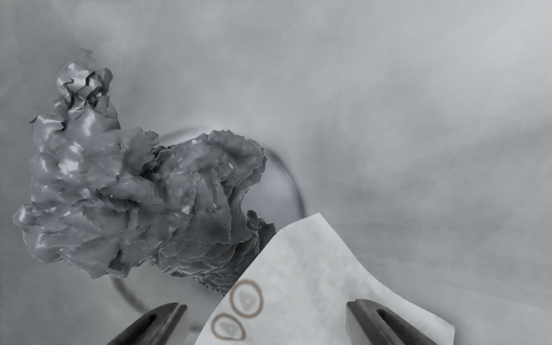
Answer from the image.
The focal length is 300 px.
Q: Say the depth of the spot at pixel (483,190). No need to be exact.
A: Around 12 cm.
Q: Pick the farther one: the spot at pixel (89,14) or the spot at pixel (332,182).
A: The spot at pixel (332,182).
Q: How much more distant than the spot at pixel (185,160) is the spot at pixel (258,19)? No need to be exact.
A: Around 3 cm.
